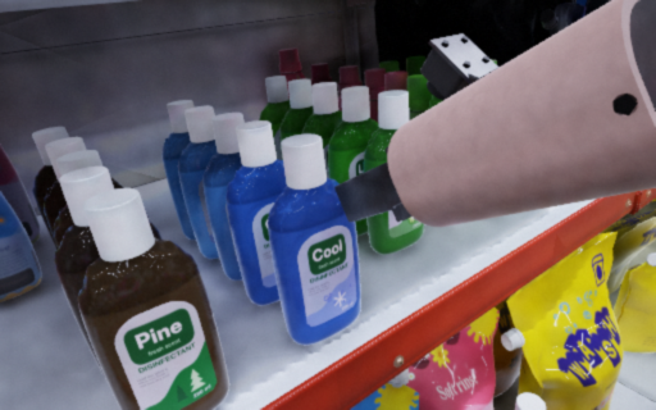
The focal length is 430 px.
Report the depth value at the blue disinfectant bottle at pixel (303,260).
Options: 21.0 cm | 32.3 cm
32.3 cm
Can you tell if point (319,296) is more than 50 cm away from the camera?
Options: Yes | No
No
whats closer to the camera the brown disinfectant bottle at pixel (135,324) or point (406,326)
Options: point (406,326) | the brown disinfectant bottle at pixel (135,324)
the brown disinfectant bottle at pixel (135,324)
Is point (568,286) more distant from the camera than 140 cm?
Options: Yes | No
No
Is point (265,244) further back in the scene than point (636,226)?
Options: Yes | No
No
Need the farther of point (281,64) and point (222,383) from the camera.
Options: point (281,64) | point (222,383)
point (281,64)
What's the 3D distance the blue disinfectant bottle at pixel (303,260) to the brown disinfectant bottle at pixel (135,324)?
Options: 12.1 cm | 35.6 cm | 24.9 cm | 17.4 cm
12.1 cm
